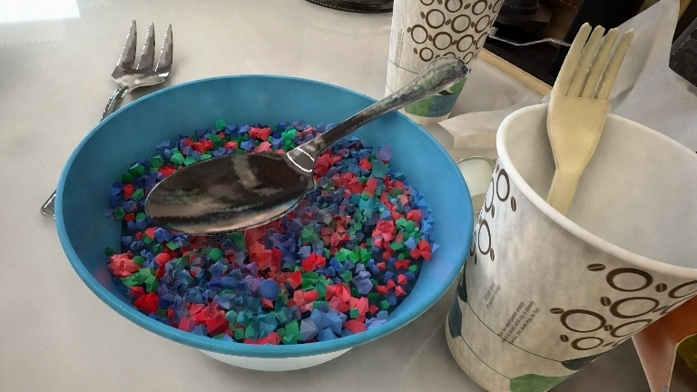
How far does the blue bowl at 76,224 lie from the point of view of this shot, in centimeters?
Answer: 17.2 centimeters
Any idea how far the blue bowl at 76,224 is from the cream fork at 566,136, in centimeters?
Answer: 19.6 centimeters
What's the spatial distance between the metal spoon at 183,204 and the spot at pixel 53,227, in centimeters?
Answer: 10.7 centimeters
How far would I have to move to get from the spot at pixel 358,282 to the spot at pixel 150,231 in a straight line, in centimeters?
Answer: 9.3 centimeters
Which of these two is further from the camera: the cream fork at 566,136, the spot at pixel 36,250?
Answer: the spot at pixel 36,250
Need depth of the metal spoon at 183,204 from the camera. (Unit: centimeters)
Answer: 18.5 centimeters
